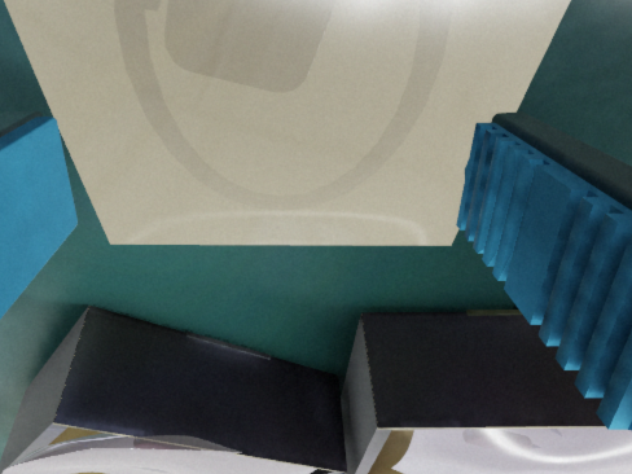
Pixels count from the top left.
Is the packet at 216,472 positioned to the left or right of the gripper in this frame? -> Looks like left.
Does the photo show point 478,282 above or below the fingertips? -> In the photo, point 478,282 is below the fingertips.
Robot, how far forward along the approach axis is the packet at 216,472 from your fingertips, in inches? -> Looks like 0.8 in.
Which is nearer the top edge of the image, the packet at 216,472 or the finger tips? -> The finger tips are closer to the top edge than the packet at 216,472.
